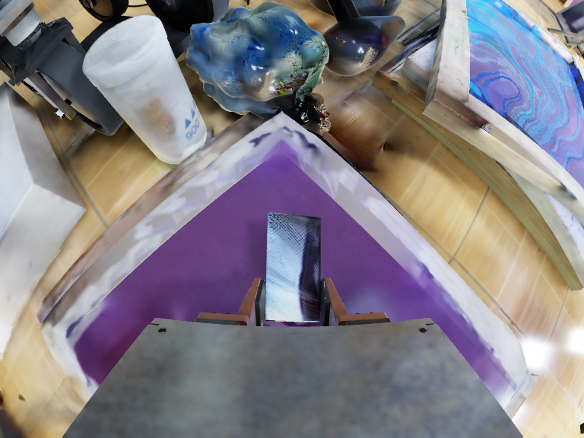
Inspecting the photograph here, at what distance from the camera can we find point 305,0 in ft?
1.55

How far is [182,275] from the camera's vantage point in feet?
0.91

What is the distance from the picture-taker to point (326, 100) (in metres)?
0.40

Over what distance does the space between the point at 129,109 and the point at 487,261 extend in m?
0.52

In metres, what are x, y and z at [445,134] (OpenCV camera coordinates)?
(0.230, -0.126, 0.343)

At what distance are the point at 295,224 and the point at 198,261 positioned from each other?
0.13 metres

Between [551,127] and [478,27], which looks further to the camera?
[478,27]

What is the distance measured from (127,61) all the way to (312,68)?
0.681 ft

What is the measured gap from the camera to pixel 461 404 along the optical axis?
0.06 metres

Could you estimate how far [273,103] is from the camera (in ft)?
1.07

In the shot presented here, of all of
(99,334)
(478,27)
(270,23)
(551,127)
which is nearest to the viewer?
(270,23)

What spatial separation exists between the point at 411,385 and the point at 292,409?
43 millimetres

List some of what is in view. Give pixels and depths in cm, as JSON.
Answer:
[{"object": "white container", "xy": [157, 95], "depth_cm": 22.5}, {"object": "card", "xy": [299, 302], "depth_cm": 19.2}]

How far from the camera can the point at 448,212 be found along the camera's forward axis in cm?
35.6

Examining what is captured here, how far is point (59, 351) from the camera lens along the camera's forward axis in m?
0.24

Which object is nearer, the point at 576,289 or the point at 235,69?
the point at 235,69

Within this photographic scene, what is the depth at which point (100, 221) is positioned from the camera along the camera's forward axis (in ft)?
1.11

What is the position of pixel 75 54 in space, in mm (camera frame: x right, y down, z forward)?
(-253, -193, 198)
